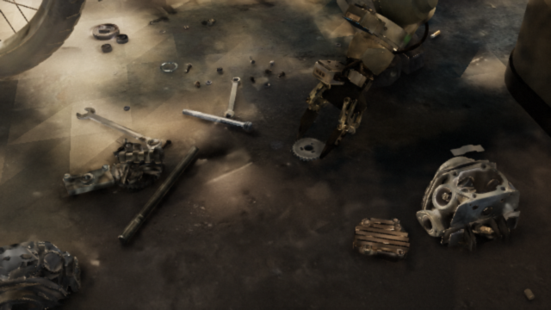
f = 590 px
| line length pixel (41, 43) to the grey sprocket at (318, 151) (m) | 0.578 |
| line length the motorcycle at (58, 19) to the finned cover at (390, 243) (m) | 0.735 |
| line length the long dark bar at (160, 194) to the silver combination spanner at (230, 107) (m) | 0.286 |
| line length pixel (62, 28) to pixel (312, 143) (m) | 0.529 |
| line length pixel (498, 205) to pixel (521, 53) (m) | 0.359 |
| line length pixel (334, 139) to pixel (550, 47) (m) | 0.415 |
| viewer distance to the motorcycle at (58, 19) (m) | 1.117 |
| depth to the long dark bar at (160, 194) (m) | 1.025 |
